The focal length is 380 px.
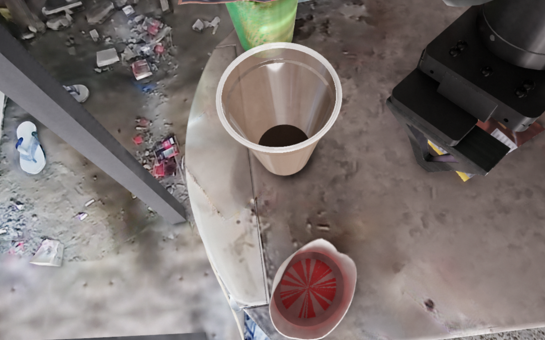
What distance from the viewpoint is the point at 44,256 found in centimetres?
138.7

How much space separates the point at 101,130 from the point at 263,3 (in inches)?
27.82

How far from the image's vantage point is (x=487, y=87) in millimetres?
192

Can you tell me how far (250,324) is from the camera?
1260 mm

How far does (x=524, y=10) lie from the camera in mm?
173

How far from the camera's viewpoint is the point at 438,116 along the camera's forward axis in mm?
211

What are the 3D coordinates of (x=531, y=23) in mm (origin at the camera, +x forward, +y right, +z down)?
(175, 117, -67)

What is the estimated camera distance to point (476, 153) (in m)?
0.206

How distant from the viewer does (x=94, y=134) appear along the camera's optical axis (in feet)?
2.683

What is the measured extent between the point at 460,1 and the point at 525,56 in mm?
48

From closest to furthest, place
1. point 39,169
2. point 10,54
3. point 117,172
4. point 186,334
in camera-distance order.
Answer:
point 10,54 → point 117,172 → point 186,334 → point 39,169

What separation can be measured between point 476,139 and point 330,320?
0.455 ft

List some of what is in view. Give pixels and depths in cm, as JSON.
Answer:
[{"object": "clear cup", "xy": [262, 93], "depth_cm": 26.8}, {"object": "red white container", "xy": [316, 309], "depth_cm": 26.4}, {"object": "white blue flip flop", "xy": [31, 148], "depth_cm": 156.3}]

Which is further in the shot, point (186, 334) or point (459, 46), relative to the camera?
point (186, 334)

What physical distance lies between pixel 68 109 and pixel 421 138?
689 mm

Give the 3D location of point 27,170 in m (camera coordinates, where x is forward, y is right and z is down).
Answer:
(1.525, -0.991, 0.002)

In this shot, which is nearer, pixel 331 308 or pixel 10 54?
pixel 331 308

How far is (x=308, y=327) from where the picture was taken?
24.0cm
